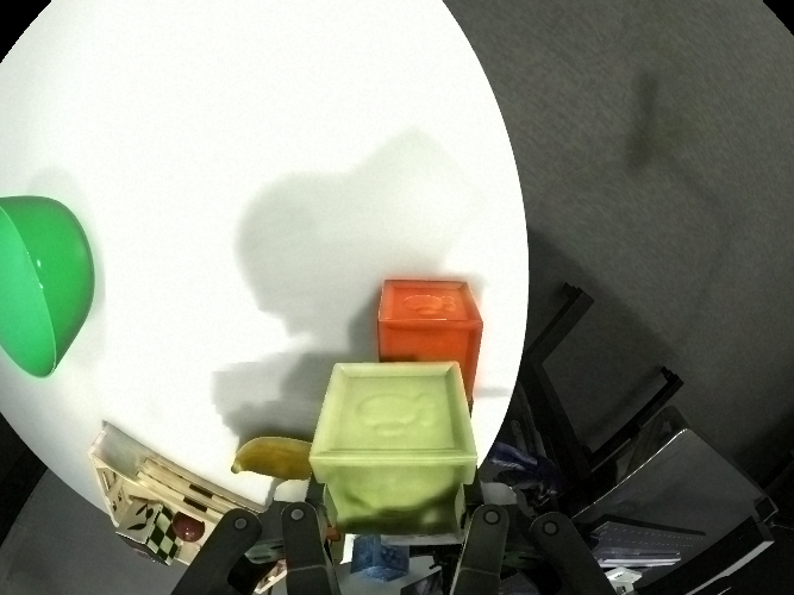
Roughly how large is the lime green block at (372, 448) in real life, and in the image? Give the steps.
True size ≈ 5.3 cm
Endpoints: (310, 448), (475, 448)
Size in pixels = 475 − 310 = 165 px
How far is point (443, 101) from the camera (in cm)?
15.6
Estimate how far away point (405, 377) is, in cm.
14.0
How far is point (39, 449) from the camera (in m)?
0.381
